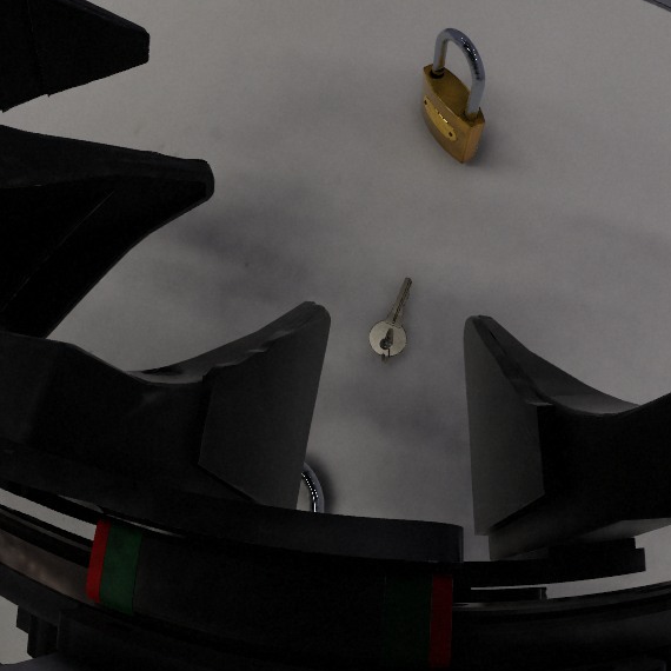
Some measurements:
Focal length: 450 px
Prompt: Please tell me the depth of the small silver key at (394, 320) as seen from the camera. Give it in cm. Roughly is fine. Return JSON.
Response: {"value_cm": 23}

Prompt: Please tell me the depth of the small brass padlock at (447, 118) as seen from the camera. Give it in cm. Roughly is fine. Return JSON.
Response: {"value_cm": 21}

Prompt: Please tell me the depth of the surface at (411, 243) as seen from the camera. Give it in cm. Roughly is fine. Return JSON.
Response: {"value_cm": 24}

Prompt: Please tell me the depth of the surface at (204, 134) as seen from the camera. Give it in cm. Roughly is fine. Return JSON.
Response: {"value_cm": 26}

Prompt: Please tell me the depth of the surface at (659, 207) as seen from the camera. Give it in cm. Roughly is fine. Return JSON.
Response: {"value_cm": 22}

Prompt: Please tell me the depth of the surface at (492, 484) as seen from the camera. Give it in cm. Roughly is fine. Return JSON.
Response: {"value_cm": 10}

